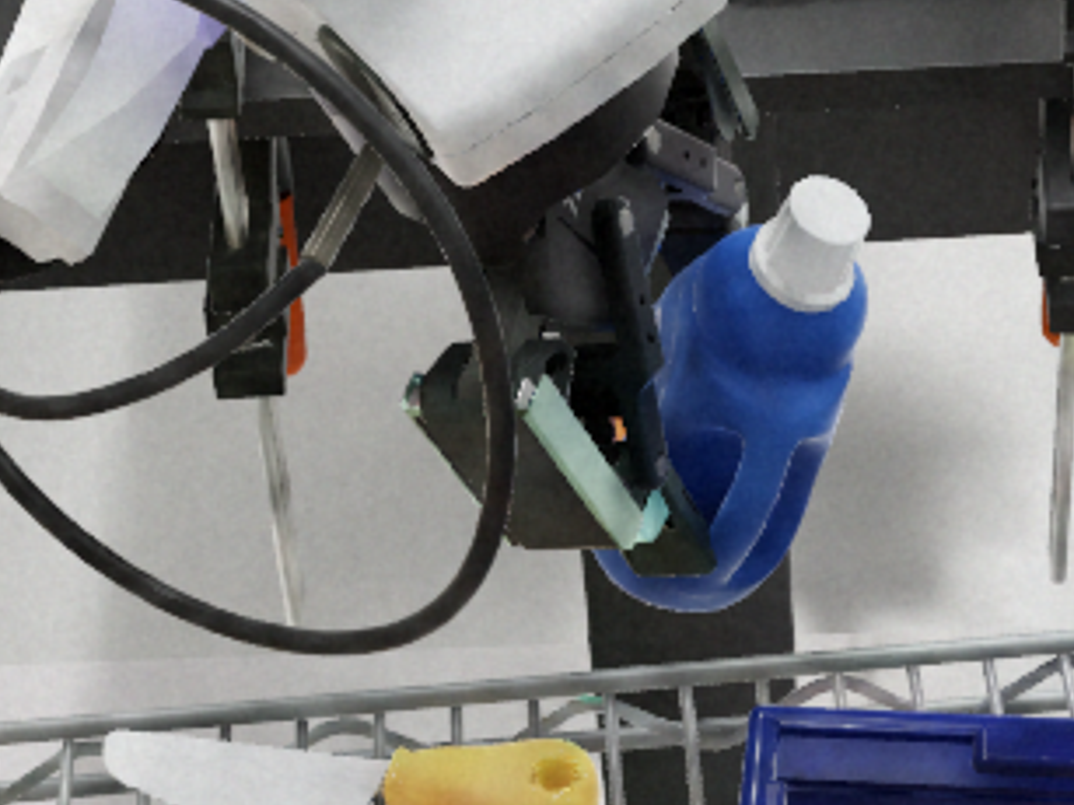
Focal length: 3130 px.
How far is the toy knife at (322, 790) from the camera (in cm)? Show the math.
Physical size ≈ 12.3 cm
Opposite edges: (126, 787), (601, 795)
Size in pixels = sqrt((601 - 126)^2 + (795 - 787)^2) = 475 px
Depth = focal length * physical size / size in pixels = 3130 * 12.3 / 475 = 81.1 cm
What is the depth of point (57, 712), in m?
1.757
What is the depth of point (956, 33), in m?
0.965
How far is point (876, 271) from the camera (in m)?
2.019
